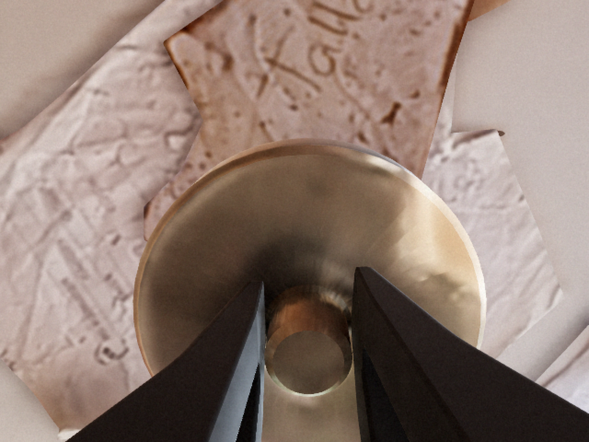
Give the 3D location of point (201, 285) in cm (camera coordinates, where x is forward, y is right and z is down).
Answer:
(9.5, -1.8, 1.2)

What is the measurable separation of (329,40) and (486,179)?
0.067 m

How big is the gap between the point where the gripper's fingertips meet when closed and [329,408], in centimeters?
2.4

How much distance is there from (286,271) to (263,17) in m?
0.087

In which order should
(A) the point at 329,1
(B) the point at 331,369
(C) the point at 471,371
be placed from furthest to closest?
(A) the point at 329,1, (B) the point at 331,369, (C) the point at 471,371

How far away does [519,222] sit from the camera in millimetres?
166

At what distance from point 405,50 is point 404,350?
116 millimetres

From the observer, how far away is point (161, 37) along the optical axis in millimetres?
150

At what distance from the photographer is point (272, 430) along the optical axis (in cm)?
10.4

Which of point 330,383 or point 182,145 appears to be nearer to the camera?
point 330,383

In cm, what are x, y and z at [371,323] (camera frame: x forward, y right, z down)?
(7.2, 1.1, 1.5)

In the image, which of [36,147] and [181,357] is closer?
[181,357]

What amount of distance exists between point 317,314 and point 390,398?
0.026 metres

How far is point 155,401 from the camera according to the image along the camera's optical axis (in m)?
0.049

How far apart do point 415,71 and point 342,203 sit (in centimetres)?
7.8

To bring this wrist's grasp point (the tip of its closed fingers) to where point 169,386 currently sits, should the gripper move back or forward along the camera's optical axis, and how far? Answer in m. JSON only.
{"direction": "back", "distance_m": 0.043}

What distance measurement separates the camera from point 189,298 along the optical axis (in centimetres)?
9.6

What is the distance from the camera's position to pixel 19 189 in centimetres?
16.3

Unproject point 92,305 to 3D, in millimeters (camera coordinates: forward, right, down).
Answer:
(175, -70, 29)

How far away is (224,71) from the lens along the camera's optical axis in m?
0.151

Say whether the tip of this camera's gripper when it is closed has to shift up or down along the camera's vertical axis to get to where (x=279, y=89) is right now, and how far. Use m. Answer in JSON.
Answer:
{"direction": "up", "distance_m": 0.055}

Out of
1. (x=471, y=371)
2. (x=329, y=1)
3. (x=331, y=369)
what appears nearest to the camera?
(x=471, y=371)

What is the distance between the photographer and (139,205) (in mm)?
165

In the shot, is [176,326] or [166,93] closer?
[176,326]

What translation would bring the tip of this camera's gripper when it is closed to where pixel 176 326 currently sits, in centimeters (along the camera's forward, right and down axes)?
(0.3, -2.6, 0.5)

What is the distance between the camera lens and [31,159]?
16.1 cm

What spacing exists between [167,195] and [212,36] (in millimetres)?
51
